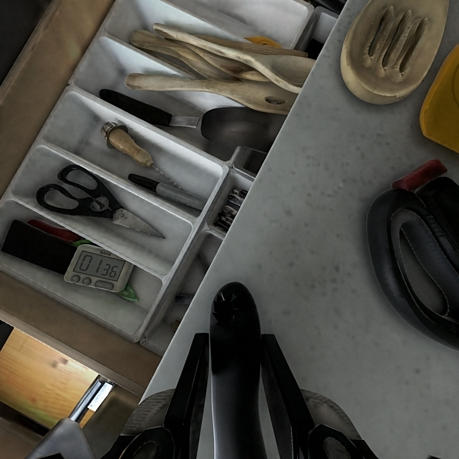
side offset from the gripper to the black slab seen at 28,250 ... left 320 mm
the wooden slotted spoon seen at 427,19 offset left or right of the gripper ... right 130 mm
jaw alignment to the wooden stirring spoon seen at 283,75 ... right 64 mm / up 259 mm
hand lateral shift for the black scissors seen at 124,219 ... left 182 mm
Wrist image vertical direction from the gripper's centerline for the black scissors seen at 124,219 ... up
the black slab seen at 28,250 vertical misalignment, end effector frame ... up 33 mm
